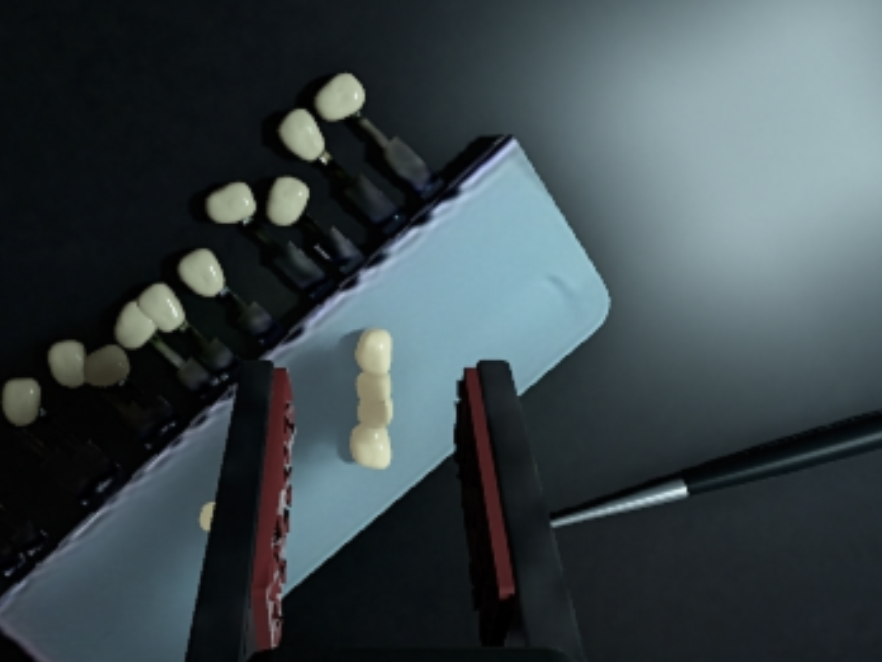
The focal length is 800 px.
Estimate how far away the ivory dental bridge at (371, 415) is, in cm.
16.7
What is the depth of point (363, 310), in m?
0.165
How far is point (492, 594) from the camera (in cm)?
10.2
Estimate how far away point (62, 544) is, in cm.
17.6
